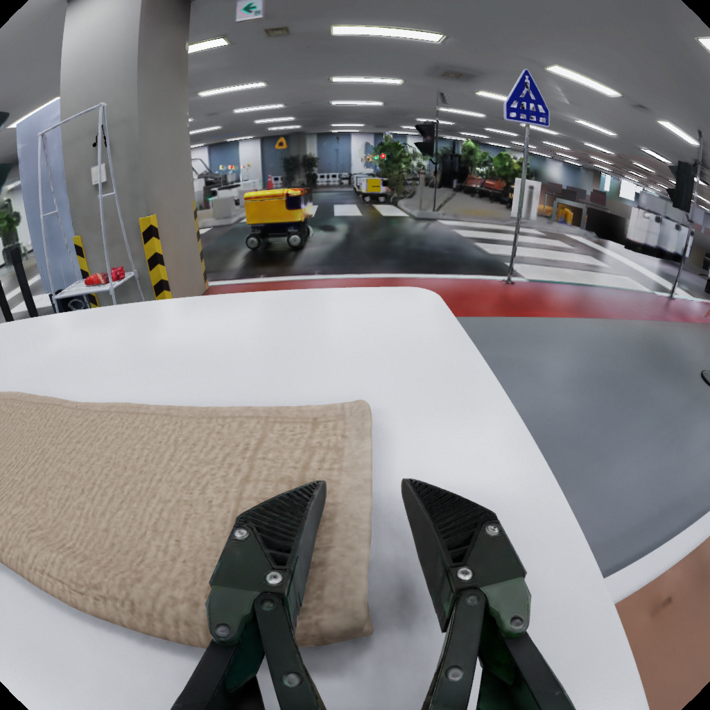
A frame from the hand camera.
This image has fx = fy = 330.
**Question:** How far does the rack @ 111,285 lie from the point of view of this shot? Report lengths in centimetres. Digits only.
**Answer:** 151

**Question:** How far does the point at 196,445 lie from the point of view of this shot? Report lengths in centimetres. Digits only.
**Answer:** 20

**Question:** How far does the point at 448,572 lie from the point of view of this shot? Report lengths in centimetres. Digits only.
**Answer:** 9

